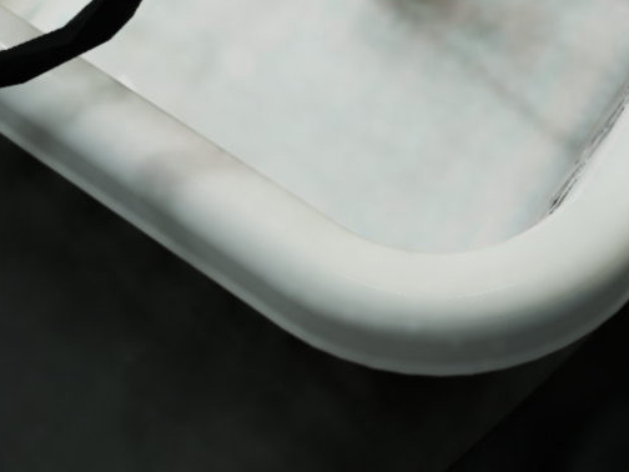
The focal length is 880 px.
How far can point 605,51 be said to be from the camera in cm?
27.1

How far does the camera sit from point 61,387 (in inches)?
9.65

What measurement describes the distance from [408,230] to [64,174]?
119mm

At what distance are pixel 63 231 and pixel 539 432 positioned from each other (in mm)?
147

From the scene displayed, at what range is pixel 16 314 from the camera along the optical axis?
0.255m

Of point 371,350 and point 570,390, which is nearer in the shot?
point 371,350

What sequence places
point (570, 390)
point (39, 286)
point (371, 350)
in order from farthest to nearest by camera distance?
point (39, 286) > point (570, 390) > point (371, 350)

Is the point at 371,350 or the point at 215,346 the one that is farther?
the point at 215,346

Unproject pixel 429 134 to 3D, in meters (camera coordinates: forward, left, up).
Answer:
(0.262, -0.035, 0.030)

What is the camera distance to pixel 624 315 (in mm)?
241

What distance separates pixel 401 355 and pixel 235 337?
12.0cm

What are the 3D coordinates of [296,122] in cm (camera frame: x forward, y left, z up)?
(26.6, 0.5, 3.4)

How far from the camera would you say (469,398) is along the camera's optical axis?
233 millimetres

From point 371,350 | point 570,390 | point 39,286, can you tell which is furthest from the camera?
point 39,286

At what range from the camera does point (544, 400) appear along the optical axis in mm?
234

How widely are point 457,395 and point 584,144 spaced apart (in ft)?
0.270

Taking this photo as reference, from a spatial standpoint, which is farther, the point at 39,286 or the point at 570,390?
the point at 39,286

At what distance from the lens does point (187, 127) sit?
0.143 meters

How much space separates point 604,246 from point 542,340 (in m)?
0.017

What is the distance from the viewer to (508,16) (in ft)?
0.910

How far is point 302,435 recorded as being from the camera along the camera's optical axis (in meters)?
0.234

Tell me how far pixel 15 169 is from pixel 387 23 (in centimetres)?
12.1

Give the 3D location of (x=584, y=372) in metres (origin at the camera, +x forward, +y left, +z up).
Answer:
(0.236, -0.074, -0.038)
